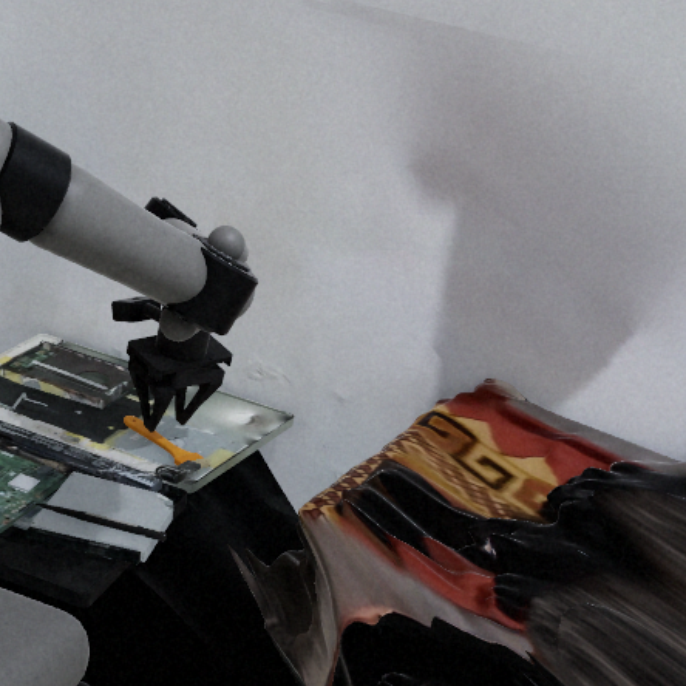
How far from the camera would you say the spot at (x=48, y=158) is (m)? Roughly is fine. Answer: 1.9 meters
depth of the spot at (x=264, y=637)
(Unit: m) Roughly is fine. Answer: 2.4 meters
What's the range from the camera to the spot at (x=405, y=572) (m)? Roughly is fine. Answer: 2.2 meters
